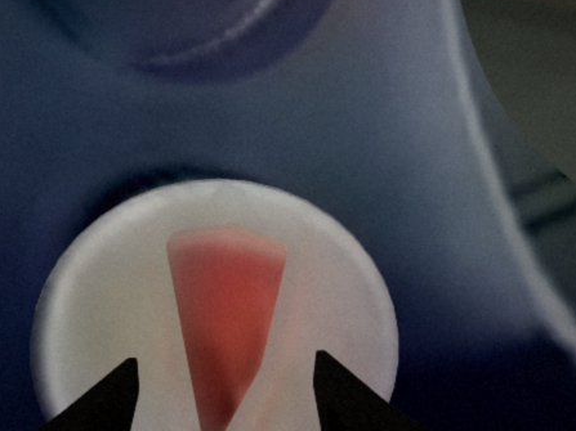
Q: how far to strafe and how far to raise or lower to aim at the red wedge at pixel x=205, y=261
Give it in millimeters. Answer in a sentence.
A: For the TCP to aim directly at the red wedge, the required in-plane correction is 9 mm to the left and 26 mm up.
Q: Relative to my fingertips, how far to the side is pixel x=513, y=214 in millimeters? Answer in a sentence.
A: The arm's lateral step to align the jaws with pixel x=513, y=214 is 141 mm to the right.
Q: How far must I translate sideways so my jaws align with pixel x=407, y=34 in millimeters? Answer in a sentence.
A: With respect to the gripper tips, the lateral displacement of pixel x=407, y=34 is 90 mm to the right.
Q: Determine whether pixel x=289, y=248 is within 20 mm of the end-effector fingertips.
A: no
Q: Is the red wedge beyond where the jaws end up after a 70 mm advance along their pointing direction?
A: no
Q: Teleop question: on the wrist feed, do I drive up or down to aim at pixel x=513, y=214? Answer in a sentence.
A: The gripper, to aim squarely at pixel x=513, y=214, must move in the image up.
